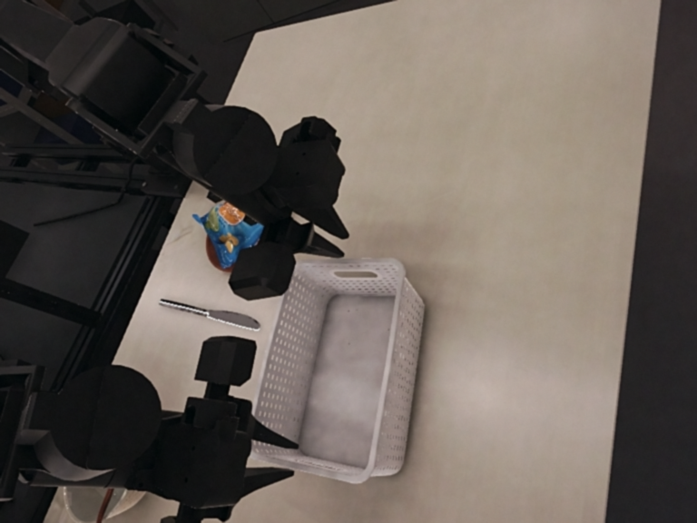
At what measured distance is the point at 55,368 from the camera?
0.869 meters

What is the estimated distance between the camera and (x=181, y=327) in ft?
2.389

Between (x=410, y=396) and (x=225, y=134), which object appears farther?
(x=410, y=396)

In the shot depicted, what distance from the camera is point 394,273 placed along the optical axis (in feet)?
1.714

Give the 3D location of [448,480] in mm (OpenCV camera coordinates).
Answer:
(98, 215, 470)

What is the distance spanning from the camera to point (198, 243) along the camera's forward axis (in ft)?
2.594

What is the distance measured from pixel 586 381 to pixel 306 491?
0.316 metres

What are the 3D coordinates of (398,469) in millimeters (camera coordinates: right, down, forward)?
(52, 213, 491)

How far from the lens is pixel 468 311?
1.742 feet

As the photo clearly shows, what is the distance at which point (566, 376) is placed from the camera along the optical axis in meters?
0.460

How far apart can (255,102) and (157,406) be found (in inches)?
27.85

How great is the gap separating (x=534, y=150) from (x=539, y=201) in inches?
2.81

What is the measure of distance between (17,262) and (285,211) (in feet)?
3.189

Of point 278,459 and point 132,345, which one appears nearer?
point 278,459

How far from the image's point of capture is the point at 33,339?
939 millimetres

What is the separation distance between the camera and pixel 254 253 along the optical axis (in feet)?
1.362

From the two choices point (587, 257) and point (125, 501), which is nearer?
point (587, 257)
